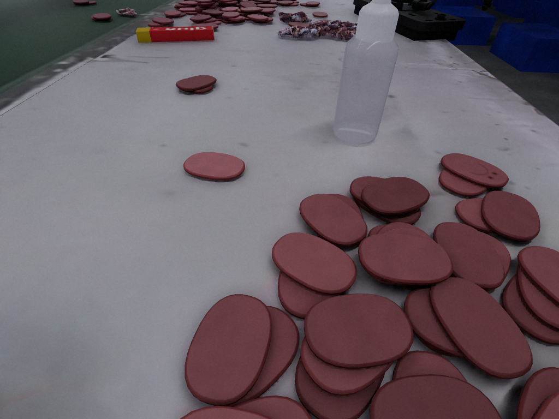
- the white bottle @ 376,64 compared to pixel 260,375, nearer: Pixel 260,375
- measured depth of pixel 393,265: 115 mm
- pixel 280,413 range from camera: 83 mm
